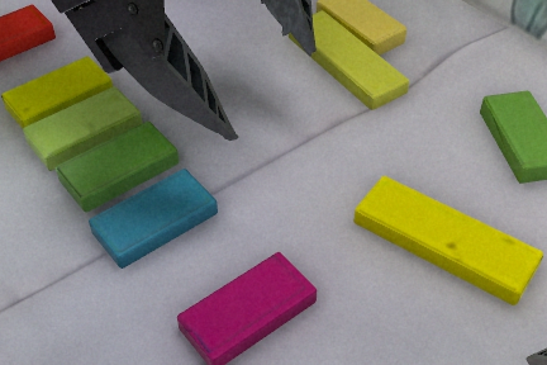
How much does the long yellow block at (434, 235) measure along its longest side?
1) 0.16 m
2) 0.09 m
2
How much does the green block at (132, 153) measure along its longest side?
1) 0.02 m
2) 0.03 m
3) 0.06 m
4) 0.12 m
3
How much does the blue block at (171, 213) measure along its longest side? Roughly is fine.
0.06 m.
Between the long yellow block at (434, 235) and the red block at (6, 43), what's closest to the camera?
1) the long yellow block
2) the red block
1
